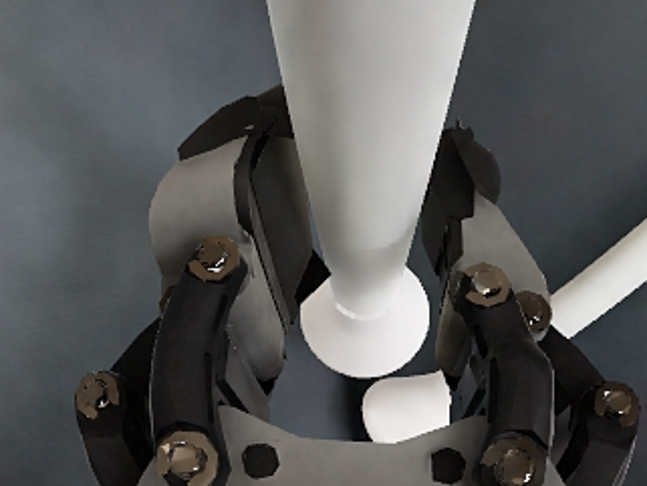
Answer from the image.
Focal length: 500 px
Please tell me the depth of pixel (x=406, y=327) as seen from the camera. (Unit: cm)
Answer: The range from the camera to pixel (x=406, y=327) is 23 cm.
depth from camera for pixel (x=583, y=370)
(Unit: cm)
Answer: Measured from the camera, pixel (x=583, y=370) is 8 cm away.
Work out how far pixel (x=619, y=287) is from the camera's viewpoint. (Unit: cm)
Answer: Pixel (x=619, y=287) is at a depth of 23 cm.
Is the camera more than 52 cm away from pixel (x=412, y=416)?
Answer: no
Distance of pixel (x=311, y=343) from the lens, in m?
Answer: In camera coordinates, pixel (x=311, y=343) has a depth of 0.25 m.
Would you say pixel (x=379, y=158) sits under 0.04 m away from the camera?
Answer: no
